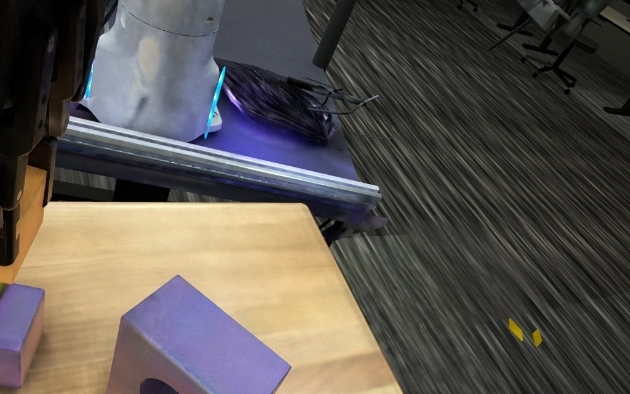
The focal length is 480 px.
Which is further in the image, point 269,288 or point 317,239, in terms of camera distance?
point 317,239

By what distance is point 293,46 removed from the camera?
3.304ft

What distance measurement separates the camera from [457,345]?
5.822 ft

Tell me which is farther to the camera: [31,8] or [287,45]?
[287,45]

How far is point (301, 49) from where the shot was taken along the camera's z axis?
3.318 feet

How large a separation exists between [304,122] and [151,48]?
25.9cm

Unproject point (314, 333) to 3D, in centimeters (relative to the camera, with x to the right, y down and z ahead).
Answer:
(0.0, 9.9, 34.9)

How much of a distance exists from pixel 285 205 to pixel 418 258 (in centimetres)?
170.4

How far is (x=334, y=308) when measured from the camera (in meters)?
0.38

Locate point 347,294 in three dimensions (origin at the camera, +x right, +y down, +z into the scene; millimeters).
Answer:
(27, 79, 391)

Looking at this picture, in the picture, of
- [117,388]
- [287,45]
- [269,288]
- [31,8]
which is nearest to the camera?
[31,8]

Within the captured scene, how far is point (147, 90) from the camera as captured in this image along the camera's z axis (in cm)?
55.0

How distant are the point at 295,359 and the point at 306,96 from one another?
0.54 m

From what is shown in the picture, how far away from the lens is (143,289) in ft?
1.06

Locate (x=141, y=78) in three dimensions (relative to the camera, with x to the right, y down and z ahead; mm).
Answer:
(-194, -132, 542)

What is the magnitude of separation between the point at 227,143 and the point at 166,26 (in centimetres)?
19.4

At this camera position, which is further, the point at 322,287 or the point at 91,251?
the point at 322,287

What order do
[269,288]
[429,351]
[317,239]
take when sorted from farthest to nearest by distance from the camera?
[429,351] > [317,239] > [269,288]

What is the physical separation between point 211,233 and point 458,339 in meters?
1.62

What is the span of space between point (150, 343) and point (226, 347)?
34 millimetres

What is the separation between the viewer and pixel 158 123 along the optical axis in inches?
22.67

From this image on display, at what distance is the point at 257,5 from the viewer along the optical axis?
1.10 meters

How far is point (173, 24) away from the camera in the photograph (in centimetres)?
50.6
